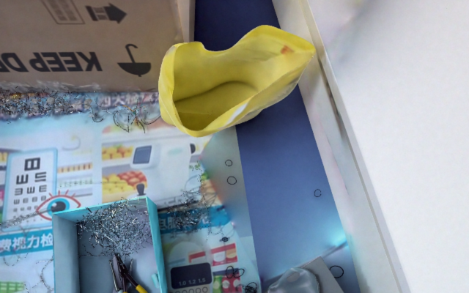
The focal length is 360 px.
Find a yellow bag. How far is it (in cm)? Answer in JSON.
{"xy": [242, 83], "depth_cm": 80.9}
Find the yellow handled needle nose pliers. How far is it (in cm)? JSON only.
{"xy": [125, 272], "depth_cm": 65.1}
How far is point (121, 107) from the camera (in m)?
0.795
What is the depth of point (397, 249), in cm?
49.3
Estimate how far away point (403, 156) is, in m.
0.540
